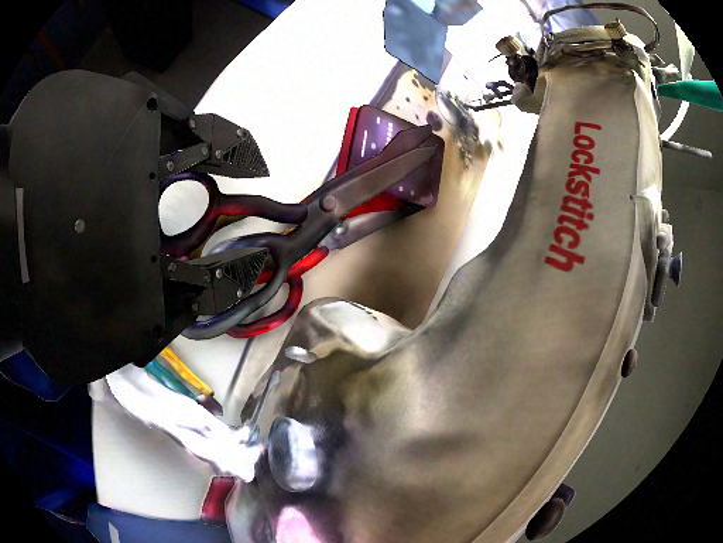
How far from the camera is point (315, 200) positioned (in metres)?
0.205

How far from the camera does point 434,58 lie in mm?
289

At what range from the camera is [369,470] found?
0.385ft

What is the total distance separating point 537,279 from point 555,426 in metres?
0.066

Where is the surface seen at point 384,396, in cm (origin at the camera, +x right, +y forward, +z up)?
(1.3, 13.8, -6.7)

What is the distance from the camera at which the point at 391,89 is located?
273 mm

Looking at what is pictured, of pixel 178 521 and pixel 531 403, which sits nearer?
pixel 531 403

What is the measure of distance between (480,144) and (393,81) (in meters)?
0.171

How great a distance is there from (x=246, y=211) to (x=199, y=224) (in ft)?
0.110

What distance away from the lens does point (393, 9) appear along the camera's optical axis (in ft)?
0.803

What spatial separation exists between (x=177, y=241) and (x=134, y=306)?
115 millimetres

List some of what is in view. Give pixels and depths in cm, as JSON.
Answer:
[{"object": "white cloth rag", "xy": [205, 430], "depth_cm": 18.3}, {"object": "sewing machine", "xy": [516, 349], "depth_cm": 10.4}, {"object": "dark-handled scissors", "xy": [341, 201], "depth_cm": 21.5}]

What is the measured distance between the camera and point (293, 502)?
0.135 m

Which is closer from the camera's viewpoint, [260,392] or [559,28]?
[260,392]

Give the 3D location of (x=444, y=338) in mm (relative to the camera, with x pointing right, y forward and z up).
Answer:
(42, 133, -34)

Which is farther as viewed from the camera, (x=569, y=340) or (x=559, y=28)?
(x=559, y=28)

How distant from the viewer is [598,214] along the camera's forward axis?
3.87 inches

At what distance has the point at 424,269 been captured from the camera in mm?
343
